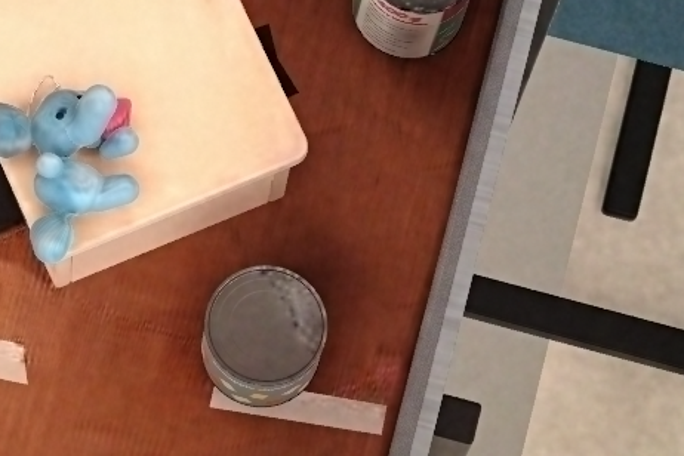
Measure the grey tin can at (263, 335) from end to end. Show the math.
Real size ≈ 6.2 cm
Edges: (204, 321), (321, 350)
Size in pixels = √((321 - 204)² + (350 - 321)²) = 121 px
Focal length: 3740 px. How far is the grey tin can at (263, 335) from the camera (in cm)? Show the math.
Depth = focal length × real size / size in pixels = 3740 × 6.2 / 121 = 191.6 cm
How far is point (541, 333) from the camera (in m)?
2.662
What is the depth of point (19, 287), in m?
2.003
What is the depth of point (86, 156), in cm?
192.2
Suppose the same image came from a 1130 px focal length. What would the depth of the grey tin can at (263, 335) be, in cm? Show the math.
Depth = focal length × real size / size in pixels = 1130 × 6.2 / 121 = 57.9 cm
